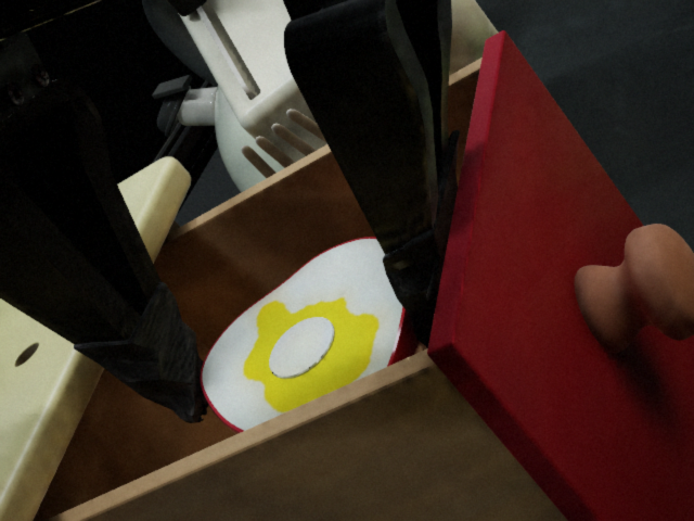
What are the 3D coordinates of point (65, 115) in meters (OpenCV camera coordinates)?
(-0.062, -0.032, 0.302)

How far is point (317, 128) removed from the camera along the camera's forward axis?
37.9 centimetres

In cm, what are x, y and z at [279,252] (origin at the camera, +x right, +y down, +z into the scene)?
(-1.8, -0.2, 36.2)

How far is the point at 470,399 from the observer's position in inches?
9.37

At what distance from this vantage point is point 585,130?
0.482m

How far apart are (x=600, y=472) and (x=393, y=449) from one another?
41 mm

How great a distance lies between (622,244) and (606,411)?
6.2 cm

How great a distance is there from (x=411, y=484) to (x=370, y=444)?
12 mm

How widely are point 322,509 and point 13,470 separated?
67 mm

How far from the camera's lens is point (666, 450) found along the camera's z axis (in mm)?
292

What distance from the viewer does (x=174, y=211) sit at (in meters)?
0.363

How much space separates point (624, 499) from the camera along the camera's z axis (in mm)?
263

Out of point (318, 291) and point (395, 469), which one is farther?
point (318, 291)

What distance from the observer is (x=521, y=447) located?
0.243m

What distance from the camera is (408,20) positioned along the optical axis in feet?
0.889

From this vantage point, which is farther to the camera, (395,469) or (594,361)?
(594,361)

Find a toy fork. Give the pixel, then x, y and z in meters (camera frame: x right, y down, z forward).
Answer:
[279, 128], at (-0.018, -0.036, 0.373)

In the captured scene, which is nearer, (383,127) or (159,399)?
(383,127)
